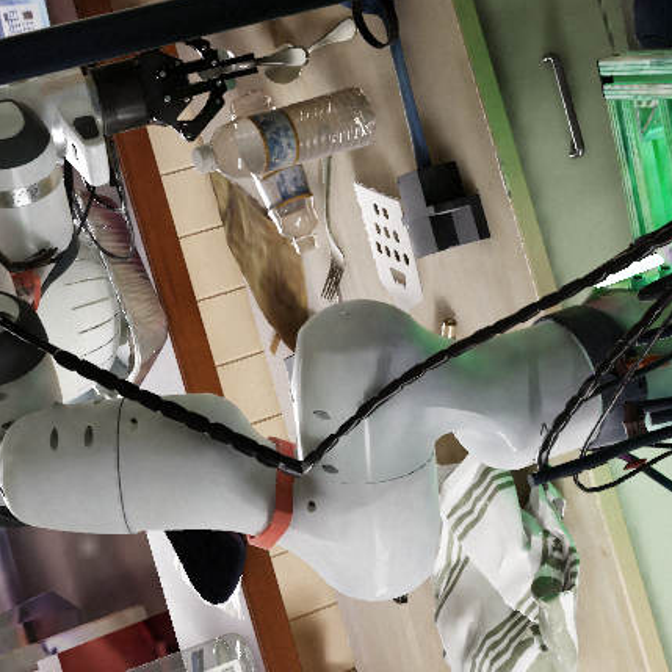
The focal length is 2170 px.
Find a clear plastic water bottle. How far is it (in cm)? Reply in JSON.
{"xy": [238, 152], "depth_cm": 218.7}
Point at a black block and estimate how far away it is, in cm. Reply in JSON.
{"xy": [428, 199], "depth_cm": 212.2}
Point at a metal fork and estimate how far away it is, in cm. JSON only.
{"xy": [339, 263], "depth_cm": 241.2}
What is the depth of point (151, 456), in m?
1.717
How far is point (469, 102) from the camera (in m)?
2.092
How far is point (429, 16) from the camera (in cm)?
211.7
